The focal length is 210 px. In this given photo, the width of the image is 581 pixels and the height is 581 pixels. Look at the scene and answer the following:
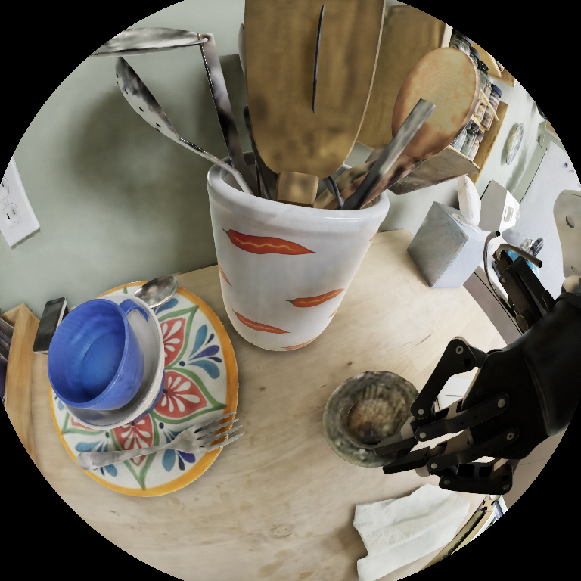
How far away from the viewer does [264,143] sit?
0.093 metres

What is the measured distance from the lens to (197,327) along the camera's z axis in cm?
22.5

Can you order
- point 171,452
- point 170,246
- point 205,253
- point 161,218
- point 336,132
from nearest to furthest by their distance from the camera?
point 336,132
point 171,452
point 161,218
point 170,246
point 205,253

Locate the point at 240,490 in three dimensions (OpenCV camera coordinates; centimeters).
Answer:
(-4.7, 18.8, 13.4)

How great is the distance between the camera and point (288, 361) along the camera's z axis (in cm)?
23.1

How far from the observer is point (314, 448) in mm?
171

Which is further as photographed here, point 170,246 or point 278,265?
point 170,246

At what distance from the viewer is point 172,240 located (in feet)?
0.819

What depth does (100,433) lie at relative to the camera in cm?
12.5

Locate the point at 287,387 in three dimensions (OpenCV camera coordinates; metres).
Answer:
(-0.003, 0.104, 0.212)

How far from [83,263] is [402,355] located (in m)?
0.453

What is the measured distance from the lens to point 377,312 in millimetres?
295

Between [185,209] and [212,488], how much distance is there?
0.308m

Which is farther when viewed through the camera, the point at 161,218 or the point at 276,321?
the point at 161,218

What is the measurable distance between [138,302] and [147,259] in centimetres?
9.6

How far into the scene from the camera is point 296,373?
0.224m

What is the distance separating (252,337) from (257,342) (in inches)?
0.41
